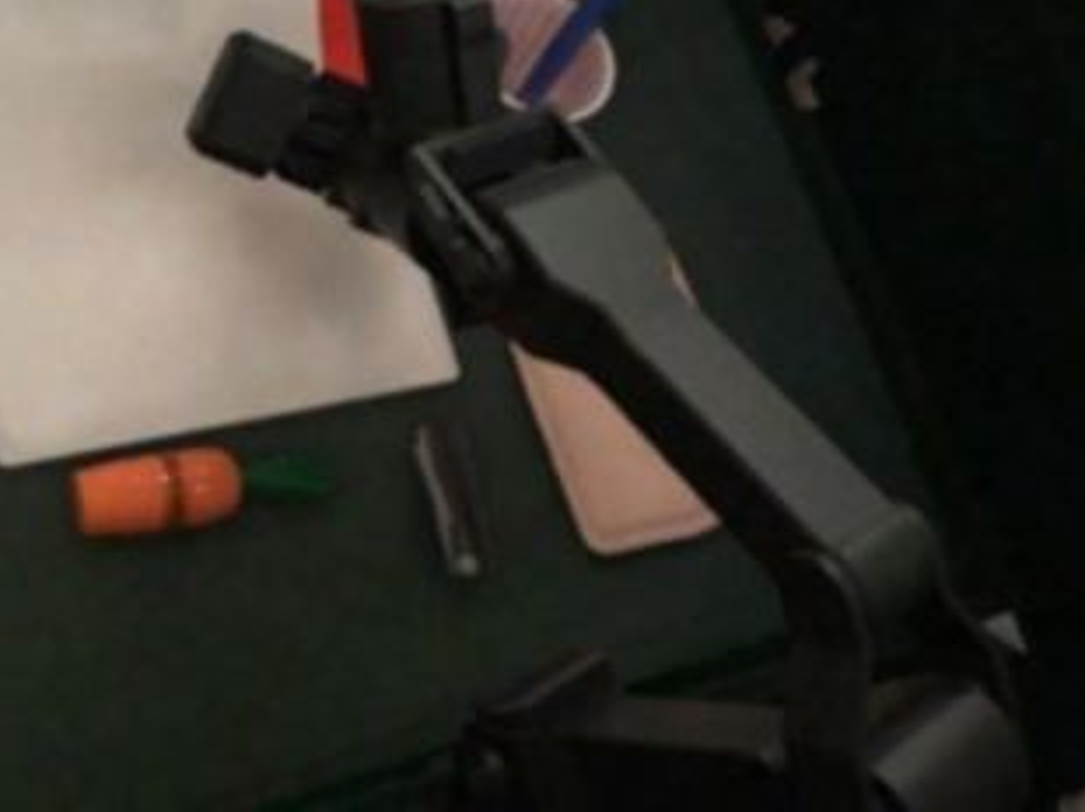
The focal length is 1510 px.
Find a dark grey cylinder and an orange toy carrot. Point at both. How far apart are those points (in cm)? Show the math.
Dark grey cylinder: pixel (463, 561), depth ≈ 88.2 cm
Orange toy carrot: pixel (183, 477), depth ≈ 82.2 cm
Gap across the image ≈ 15.8 cm
Depth gap = 88.2 − 82.2 = 6.0 cm
Straight-line distance = √(gap across the image² + depth gap²) = √(15.8² + 6.0²) = 16.9 cm
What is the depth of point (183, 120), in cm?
95.6
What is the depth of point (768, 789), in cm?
59.2
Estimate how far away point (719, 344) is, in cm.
57.9
